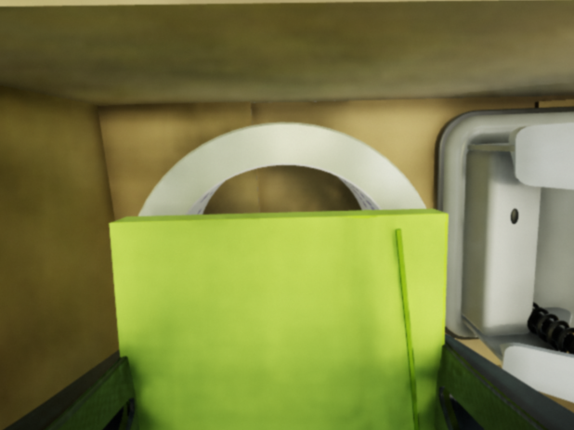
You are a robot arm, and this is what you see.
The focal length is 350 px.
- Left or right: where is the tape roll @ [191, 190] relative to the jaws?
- Left
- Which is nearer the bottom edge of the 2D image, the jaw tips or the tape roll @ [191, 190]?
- The jaw tips
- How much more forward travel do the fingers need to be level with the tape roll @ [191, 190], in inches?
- 1.3in
